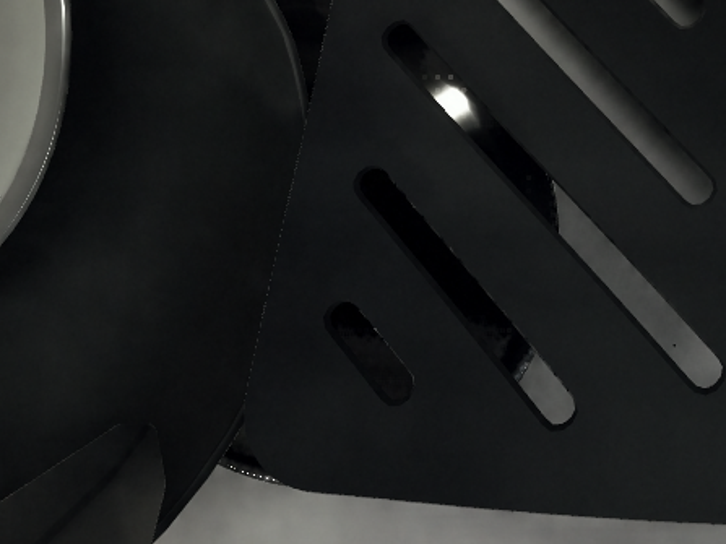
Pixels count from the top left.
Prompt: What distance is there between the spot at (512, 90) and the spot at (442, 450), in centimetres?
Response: 5.2 cm.

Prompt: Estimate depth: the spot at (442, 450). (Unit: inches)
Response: 4.9 in.

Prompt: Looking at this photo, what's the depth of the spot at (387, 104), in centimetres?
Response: 13.9 cm.

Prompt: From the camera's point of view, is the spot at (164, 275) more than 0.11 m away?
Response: Yes.

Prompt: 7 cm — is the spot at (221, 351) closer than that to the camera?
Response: No.

